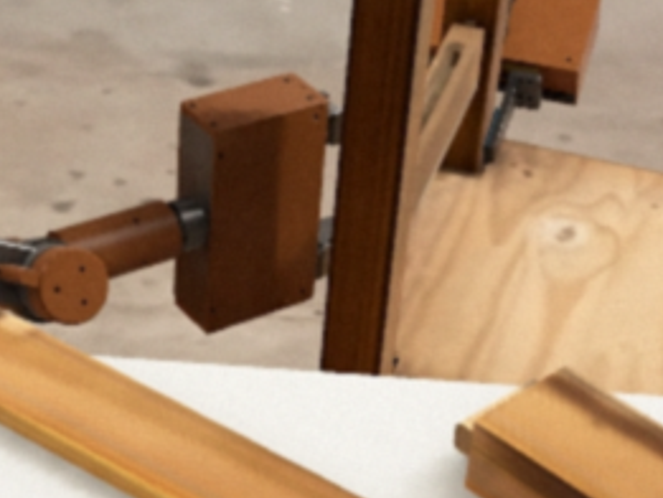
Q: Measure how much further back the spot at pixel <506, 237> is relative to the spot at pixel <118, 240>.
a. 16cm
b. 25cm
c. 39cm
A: b
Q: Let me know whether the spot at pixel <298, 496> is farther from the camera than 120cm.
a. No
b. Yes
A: a
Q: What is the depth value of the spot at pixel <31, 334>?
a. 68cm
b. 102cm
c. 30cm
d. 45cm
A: a
